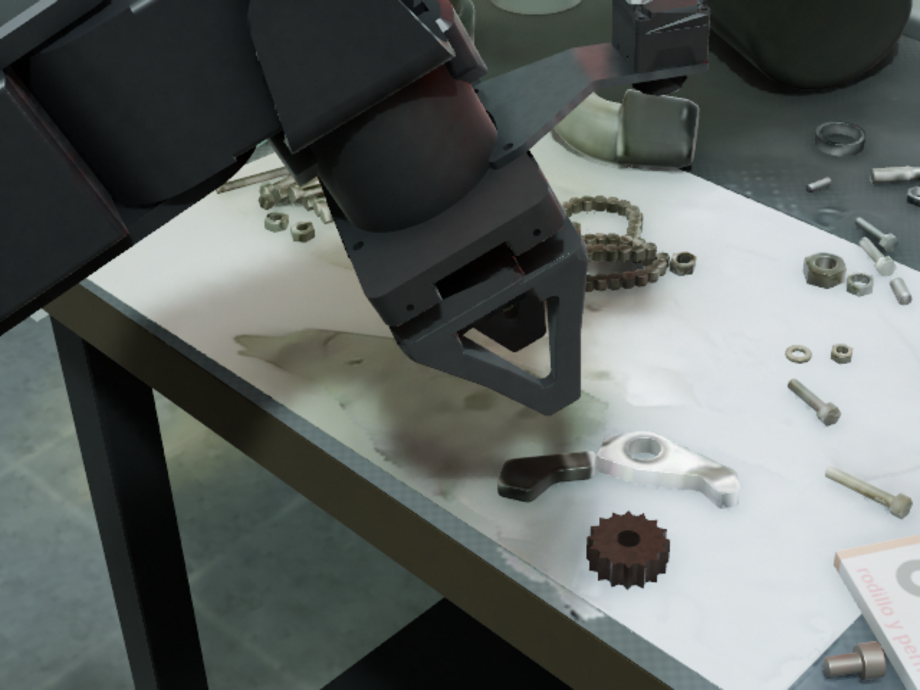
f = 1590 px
When you look at this picture and think about how far things are from the camera, which would you say is nearer, the dark gear wheel at (621, 549) or the timing chain at (647, 253)?
Answer: the dark gear wheel
How far is it from the dark gear wheel at (621, 549) over to the timing chain at (647, 253)? A rough figure will do.
Answer: About 8 inches, straight-line.
